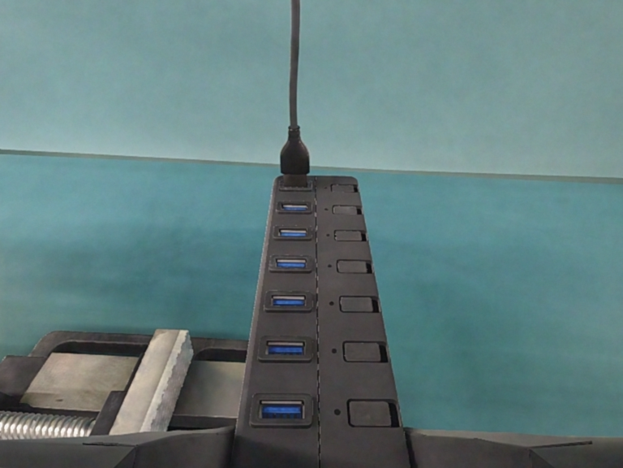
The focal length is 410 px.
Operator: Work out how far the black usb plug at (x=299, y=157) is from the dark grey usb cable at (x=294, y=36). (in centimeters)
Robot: 5.5
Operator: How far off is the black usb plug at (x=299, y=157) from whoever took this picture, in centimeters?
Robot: 20.1
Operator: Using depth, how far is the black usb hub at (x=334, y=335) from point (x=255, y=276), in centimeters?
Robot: 21.1
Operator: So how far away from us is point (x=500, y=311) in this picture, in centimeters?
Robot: 31.4
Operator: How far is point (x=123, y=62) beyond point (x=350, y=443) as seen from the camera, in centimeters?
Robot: 34.7
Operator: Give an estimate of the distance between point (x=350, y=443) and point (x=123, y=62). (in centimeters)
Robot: 47.7
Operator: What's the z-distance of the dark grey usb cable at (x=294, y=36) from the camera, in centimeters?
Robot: 16.6
